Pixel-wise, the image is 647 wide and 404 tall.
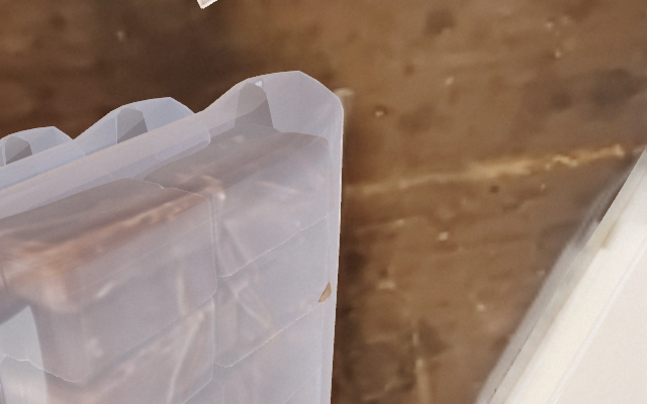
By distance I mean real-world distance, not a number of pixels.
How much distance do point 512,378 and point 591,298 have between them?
46 mm

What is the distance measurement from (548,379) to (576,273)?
0.042m

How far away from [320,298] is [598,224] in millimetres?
102

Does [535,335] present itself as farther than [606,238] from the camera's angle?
Yes

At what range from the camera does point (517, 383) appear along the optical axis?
27.1 centimetres

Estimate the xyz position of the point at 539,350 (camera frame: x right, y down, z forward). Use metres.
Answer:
(0.078, 0.054, 0.264)

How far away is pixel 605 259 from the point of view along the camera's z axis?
0.247 meters

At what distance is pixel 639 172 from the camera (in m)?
0.241

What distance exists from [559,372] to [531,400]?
0.016 m

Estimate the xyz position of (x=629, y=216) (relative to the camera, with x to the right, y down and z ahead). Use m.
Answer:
(0.101, 0.005, 0.241)

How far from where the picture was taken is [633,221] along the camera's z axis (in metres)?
0.241

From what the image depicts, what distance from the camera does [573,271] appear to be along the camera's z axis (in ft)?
0.849

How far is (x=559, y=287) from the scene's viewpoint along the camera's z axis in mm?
264

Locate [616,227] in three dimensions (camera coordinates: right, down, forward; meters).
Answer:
(0.098, 0.009, 0.243)

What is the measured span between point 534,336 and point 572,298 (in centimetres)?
2.4

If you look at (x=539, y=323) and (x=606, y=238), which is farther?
(x=539, y=323)

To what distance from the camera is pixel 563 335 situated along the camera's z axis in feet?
0.851

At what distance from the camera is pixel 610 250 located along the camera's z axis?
9.66 inches

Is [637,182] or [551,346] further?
[551,346]

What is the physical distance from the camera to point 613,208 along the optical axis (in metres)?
0.248
